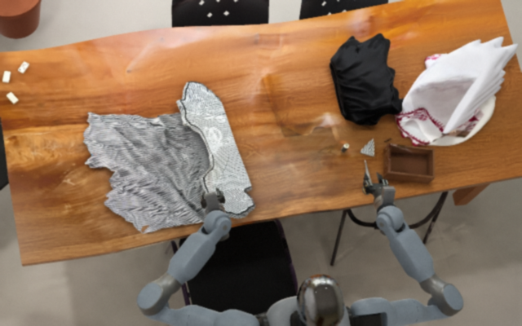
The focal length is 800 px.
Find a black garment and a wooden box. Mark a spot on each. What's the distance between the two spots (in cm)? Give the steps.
Black garment: pixel (374, 96), depth: about 341.8 cm
Wooden box: pixel (406, 157), depth: about 344.9 cm
Difference across the image: about 29.6 cm
Depth difference = 344.9 - 341.8 = 3.1 cm
Straight-line distance = sqrt(difference across the image^2 + depth difference^2) = sqrt(29.6^2 + 3.1^2) = 29.8 cm
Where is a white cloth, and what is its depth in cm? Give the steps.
Location: (471, 77)
Opposite edges: (427, 144), (482, 43)
Size in the image = sqrt((482 - 427)^2 + (144 - 43)^2) = 115 px
Real size: about 50.3 cm
Distance = focal length * real size / size in the image = 800 * 50.3 / 115 = 349.9 cm
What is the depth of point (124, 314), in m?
3.795
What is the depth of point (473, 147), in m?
3.520
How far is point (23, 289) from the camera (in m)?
3.773
